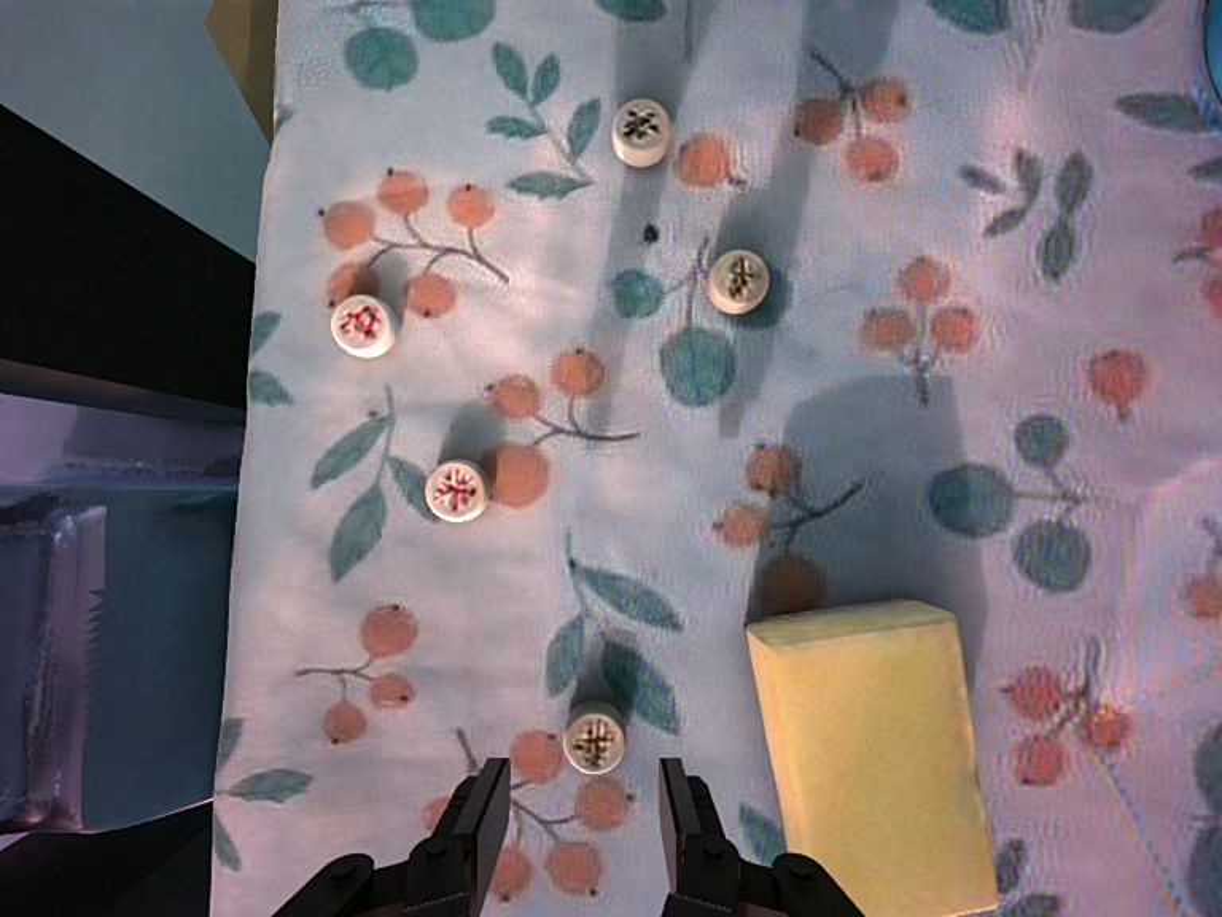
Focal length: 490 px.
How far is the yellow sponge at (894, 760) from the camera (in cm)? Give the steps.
True size ≈ 6.9 cm
Opposite edges: (773, 779), (975, 749)
Size in the image = √((975 − 773)² + (779 − 749)²) = 204 px
Depth = focal length × true size / size in the image = 490 × 6.9 / 204 = 16.6 cm
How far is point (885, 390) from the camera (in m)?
0.204
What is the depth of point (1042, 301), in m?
0.206
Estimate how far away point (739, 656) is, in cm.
19.7
